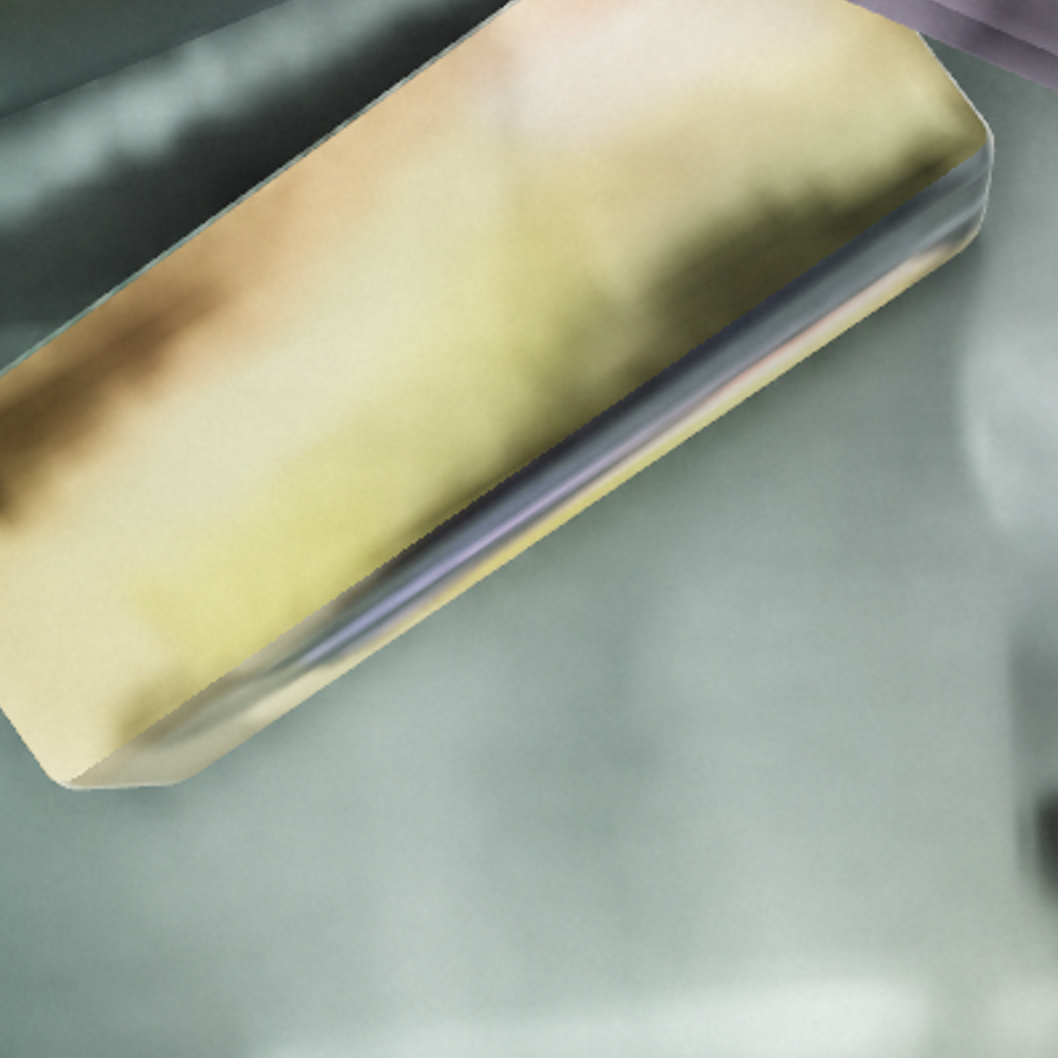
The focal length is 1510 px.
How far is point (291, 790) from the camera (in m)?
0.100
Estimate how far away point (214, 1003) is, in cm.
10.1
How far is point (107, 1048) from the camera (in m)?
0.101
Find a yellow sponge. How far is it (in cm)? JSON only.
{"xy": [419, 433], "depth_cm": 8.5}
